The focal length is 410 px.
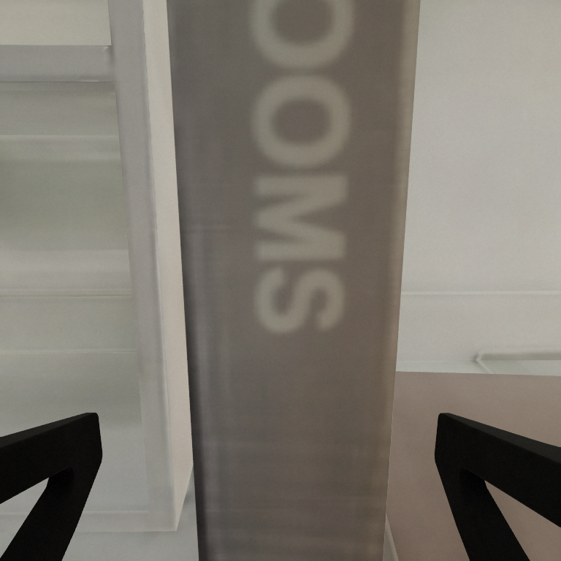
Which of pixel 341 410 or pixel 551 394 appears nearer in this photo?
pixel 341 410

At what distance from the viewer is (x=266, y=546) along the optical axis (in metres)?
0.09

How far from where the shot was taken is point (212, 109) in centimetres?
6.7

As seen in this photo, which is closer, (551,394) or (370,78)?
(370,78)

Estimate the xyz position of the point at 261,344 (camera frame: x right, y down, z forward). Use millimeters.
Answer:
(-3, 12, 76)

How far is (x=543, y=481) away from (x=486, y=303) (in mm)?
426

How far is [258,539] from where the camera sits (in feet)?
0.28

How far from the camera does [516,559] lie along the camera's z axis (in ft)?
0.27

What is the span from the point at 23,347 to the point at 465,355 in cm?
49.0

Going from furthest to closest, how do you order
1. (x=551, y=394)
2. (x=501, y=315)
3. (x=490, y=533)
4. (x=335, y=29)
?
(x=501, y=315)
(x=551, y=394)
(x=490, y=533)
(x=335, y=29)

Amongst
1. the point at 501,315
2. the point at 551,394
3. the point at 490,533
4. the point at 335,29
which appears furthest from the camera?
the point at 501,315

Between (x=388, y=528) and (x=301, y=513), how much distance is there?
9.2 cm

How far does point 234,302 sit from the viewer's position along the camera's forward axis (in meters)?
0.07

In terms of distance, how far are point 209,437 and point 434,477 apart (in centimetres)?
13.8

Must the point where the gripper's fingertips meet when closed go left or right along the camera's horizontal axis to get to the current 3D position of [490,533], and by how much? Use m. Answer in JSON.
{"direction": "right", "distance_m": 0.047}

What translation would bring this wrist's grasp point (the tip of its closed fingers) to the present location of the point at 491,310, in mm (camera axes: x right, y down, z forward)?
(236, -8, 343)

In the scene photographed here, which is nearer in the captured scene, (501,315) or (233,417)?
(233,417)

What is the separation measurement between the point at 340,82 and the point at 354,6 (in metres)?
0.01

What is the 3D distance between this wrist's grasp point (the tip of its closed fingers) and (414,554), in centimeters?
8.0

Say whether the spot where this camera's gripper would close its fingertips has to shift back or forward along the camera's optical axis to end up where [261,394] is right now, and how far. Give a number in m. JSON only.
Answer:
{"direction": "back", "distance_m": 0.031}

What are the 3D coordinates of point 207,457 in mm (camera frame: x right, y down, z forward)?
(-15, 35, 82)

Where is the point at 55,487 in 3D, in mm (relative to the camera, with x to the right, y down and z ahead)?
(-51, 47, 94)

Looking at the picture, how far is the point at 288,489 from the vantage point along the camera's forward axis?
0.08 m

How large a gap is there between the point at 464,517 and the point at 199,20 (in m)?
0.11

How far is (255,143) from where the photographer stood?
0.224 feet

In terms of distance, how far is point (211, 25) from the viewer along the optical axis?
0.211ft

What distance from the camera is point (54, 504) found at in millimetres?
91
